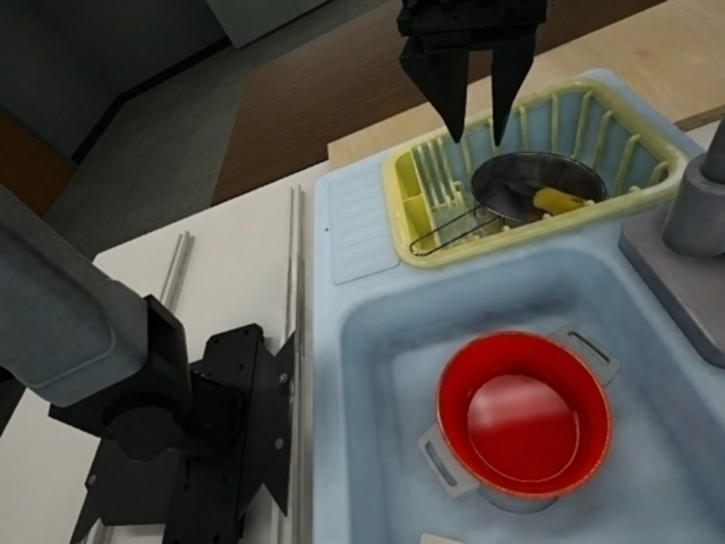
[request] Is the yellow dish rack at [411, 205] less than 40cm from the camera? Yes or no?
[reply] Yes.
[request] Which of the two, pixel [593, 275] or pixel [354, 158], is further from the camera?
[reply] Pixel [354, 158].
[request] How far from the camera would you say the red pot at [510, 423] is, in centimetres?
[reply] 22.9cm.
